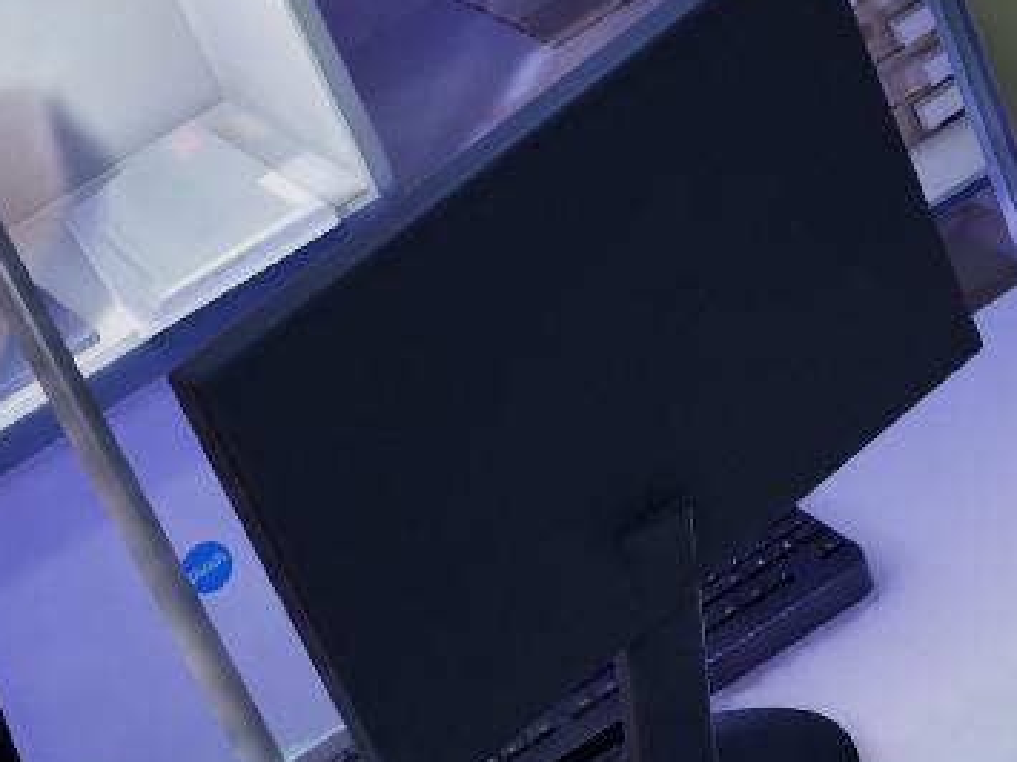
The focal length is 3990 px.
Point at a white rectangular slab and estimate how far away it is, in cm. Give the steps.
Location: (244, 210)
Opposite edges: (102, 277), (269, 169)
Span in pixels = √((269 - 102)² + (277 - 169)²) = 199 px
Actual span ≈ 19.1 cm
Distance = focal length × actual span / span in pixels = 3990 × 19.1 / 199 = 383.0 cm
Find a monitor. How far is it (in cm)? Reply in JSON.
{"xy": [557, 422], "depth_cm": 212.3}
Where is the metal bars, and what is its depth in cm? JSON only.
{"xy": [164, 577], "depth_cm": 203.0}
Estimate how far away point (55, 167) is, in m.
3.950
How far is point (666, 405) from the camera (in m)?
2.165
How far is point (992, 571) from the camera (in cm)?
248.8
